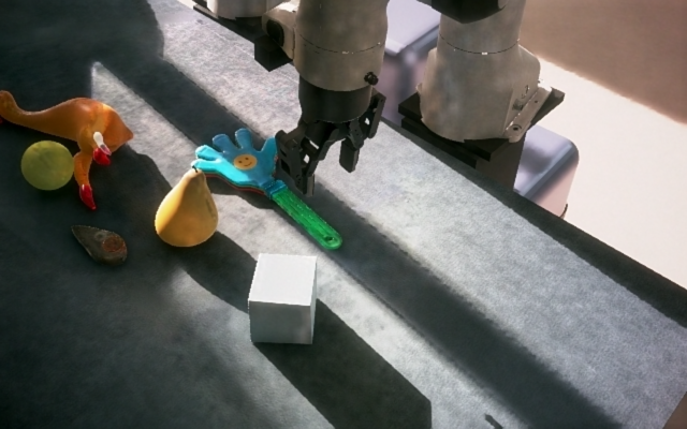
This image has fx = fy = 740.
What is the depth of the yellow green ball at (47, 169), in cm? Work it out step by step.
Actual size ≈ 6.5 cm
Edges: (47, 140), (47, 189)
Size in pixels = 189 − 140 = 49 px
Depth = focal length × actual size / size in pixels = 740 × 6.5 / 49 = 98.2 cm
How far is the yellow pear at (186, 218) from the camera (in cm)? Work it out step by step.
Actual size ≈ 8.3 cm
Edges: (167, 242), (209, 190)
Size in pixels = √((209 − 167)² + (242 − 190)²) = 67 px
Depth = focal length × actual size / size in pixels = 740 × 8.3 / 67 = 91.7 cm
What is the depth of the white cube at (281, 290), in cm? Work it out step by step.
Actual size ≈ 9.8 cm
Edges: (279, 343), (284, 255)
Size in pixels = √((284 − 279)² + (343 − 255)²) = 88 px
Depth = focal length × actual size / size in pixels = 740 × 9.8 / 88 = 82.4 cm
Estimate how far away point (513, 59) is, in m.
1.021
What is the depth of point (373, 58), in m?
0.690
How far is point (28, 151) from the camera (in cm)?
96.3
